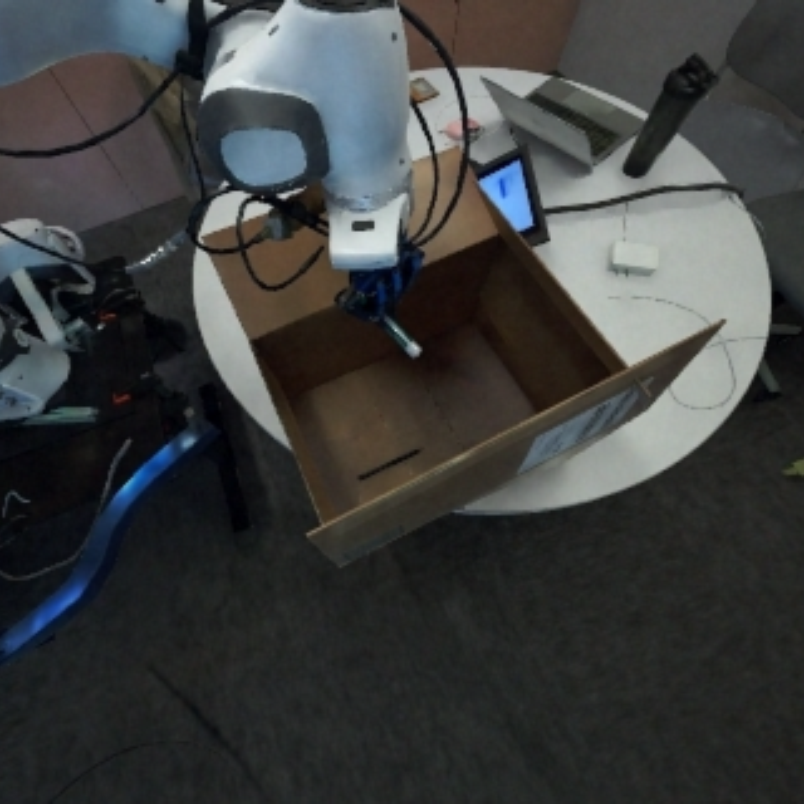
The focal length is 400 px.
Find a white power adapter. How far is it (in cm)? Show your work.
Pixel: (629, 255)
Endpoints: (606, 258), (657, 258)
Apparent size = 657 − 606 = 51 px
Real size ≈ 10.9 cm
Distance = focal length × real size ÷ apparent size = 400 × 10.9 ÷ 51 = 85.5 cm
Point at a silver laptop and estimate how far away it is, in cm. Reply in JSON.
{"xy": [609, 129], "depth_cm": 109.0}
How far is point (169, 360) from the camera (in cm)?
179.0
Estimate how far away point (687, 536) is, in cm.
135.7
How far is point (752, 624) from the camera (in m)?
1.248
